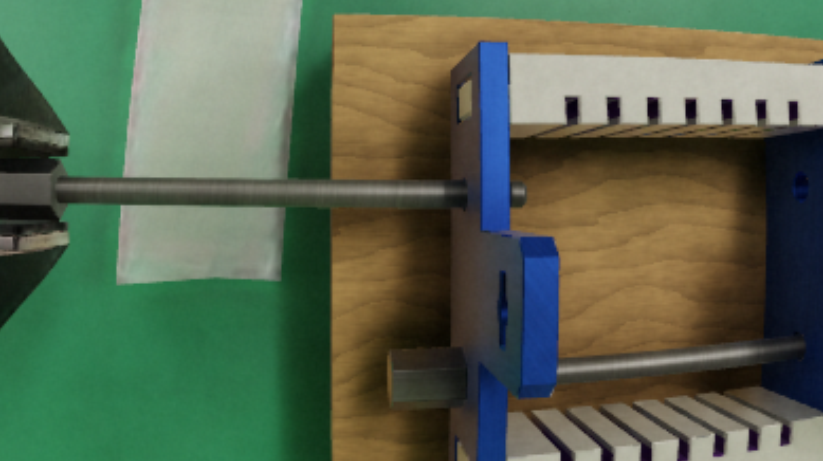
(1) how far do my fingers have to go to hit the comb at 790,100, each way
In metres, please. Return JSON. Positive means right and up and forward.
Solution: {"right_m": 0.174, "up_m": 0.020, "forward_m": 0.005}
